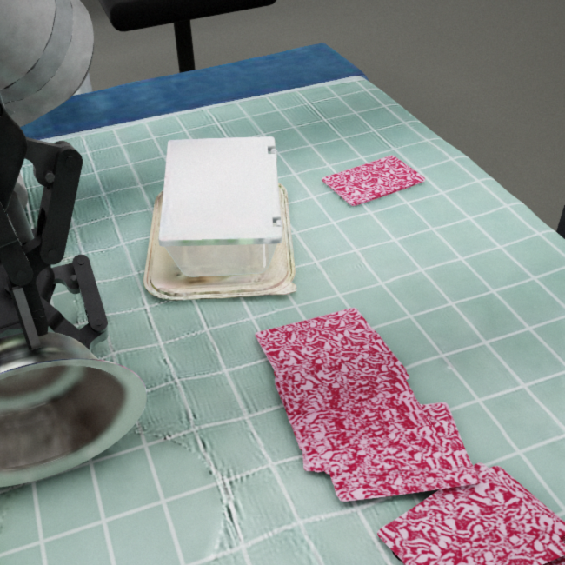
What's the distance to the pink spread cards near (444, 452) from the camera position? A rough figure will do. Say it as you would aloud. forty-five centimetres
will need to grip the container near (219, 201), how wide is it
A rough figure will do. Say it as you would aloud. ten centimetres
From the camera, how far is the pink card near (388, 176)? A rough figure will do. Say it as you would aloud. sixty-nine centimetres
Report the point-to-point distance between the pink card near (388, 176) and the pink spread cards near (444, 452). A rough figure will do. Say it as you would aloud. thirty-four centimetres
